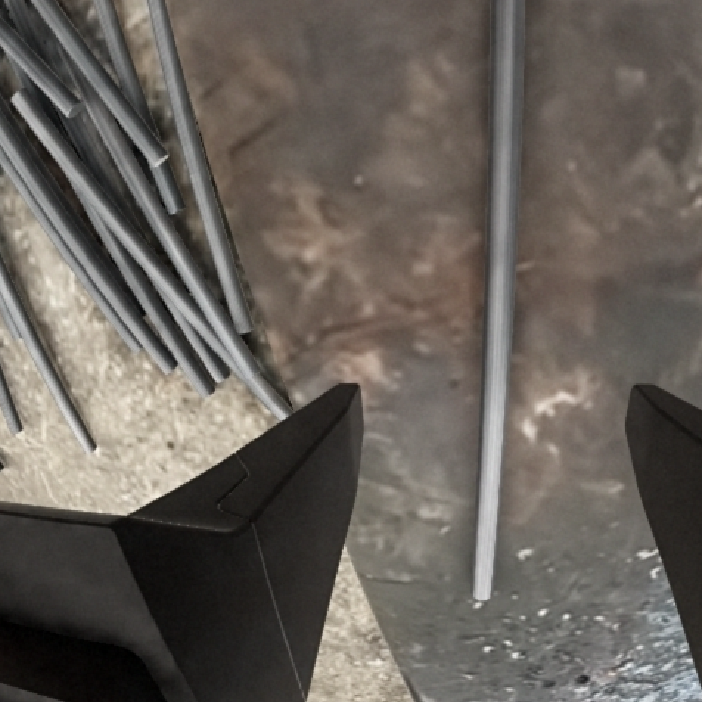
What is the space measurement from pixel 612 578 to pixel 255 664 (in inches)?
4.71

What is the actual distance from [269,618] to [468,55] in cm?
9.6

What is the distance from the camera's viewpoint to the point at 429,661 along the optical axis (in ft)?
0.553

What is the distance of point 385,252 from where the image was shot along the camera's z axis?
0.115 meters

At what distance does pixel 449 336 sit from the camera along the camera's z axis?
0.396ft

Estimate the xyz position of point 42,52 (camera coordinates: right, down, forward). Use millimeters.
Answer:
(-101, -94, 157)

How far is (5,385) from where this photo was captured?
21.4 centimetres

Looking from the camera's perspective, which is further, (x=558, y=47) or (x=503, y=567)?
(x=503, y=567)

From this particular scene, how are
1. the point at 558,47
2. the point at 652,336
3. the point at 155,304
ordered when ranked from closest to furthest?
the point at 558,47 < the point at 652,336 < the point at 155,304

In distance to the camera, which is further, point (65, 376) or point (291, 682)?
point (65, 376)

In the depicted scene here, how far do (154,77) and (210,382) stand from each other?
0.102 meters

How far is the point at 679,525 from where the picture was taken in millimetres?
79

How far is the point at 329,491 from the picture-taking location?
8.8cm

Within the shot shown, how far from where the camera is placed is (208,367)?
0.197 m

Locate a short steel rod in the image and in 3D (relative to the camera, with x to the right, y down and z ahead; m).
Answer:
(47, 130), at (-0.094, -0.067, 0.158)

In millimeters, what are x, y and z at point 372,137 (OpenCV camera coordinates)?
(3, -40, 106)

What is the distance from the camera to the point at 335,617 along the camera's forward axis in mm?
252

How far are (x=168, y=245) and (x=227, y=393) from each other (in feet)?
0.189
